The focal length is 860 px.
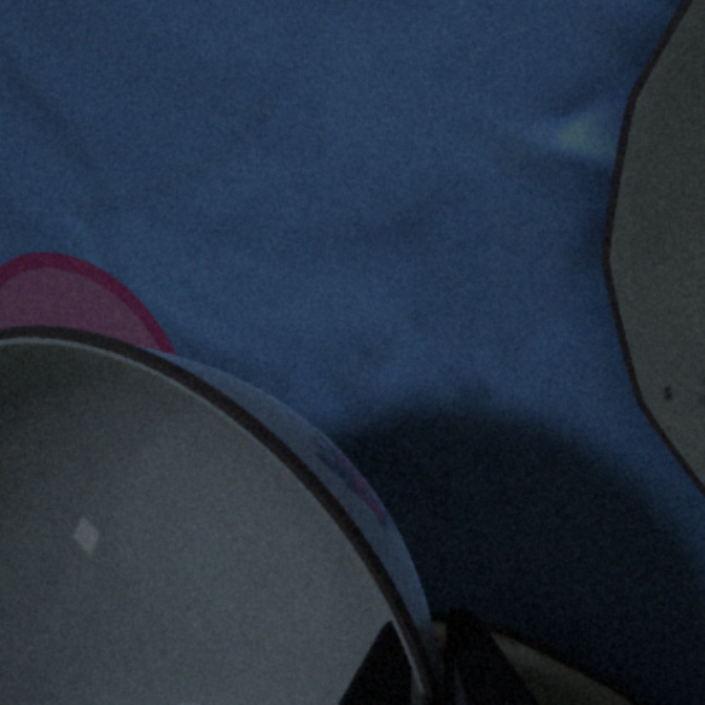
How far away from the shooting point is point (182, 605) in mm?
140

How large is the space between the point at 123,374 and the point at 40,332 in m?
0.022

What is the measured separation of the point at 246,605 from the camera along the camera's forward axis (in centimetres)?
13.5

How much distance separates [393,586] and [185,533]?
6.1 centimetres

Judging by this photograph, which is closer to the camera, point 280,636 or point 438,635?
point 280,636

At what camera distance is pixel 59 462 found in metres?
0.132

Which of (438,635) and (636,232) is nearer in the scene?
(636,232)

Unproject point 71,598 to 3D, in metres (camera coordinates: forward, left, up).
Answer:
(0.141, 0.047, -0.041)

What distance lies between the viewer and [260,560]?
13.0 cm

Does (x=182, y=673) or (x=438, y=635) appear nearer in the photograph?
(x=182, y=673)

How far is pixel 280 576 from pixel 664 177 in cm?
8.1

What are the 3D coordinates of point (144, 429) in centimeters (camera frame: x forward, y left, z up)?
(12.8, 3.1, -1.2)

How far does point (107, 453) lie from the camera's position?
0.132m

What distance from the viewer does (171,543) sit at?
0.138m

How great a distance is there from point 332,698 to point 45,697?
4.8 centimetres

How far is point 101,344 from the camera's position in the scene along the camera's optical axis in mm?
91

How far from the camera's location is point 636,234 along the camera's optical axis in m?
0.123

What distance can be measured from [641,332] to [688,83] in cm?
3.5

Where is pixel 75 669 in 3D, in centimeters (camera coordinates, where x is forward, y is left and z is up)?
(14.0, 4.6, -5.2)

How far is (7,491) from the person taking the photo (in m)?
0.132

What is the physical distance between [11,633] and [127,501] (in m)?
0.029
